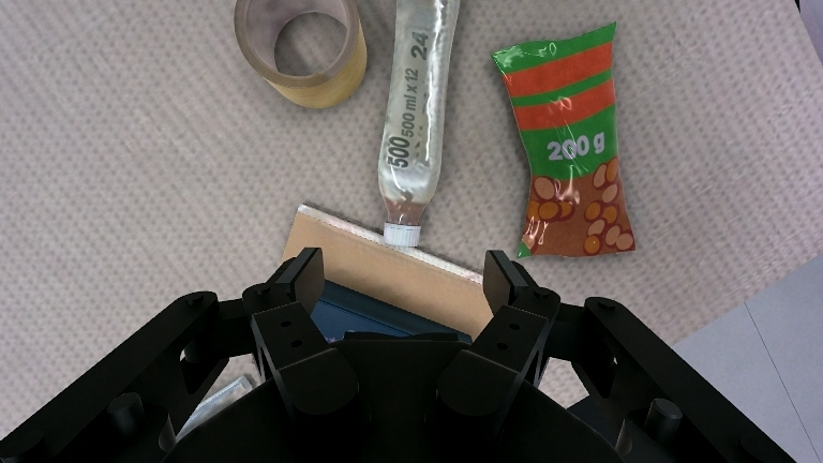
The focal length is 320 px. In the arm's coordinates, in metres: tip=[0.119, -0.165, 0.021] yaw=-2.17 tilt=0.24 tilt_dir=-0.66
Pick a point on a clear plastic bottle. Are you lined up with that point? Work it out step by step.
Clear plastic bottle: at (409, 98)
Where the gripper would land: (403, 238)
Error right in the image ≈ 0.002 m
Error up in the image ≈ 0.108 m
Image right, in the arm's axes = (cos(yaw), sin(yaw)) = (cos(-2.17), sin(-2.17)) = (-0.564, -0.826)
Image up, in the arm's axes = (-sin(yaw), cos(yaw)) = (0.826, -0.564)
Move = error right × image right + error up × image up = 0.002 × (-0.564, -0.826) + 0.108 × (0.826, -0.564) = (0.088, -0.063) m
New position = tip + move = (0.119, -0.165) + (0.088, -0.063) = (0.207, -0.228) m
Distance to move = √(0.088² + (-0.063)²) = 0.108 m
Lined up (within 0.02 m)? 0.108 ≥ 0.02, so no
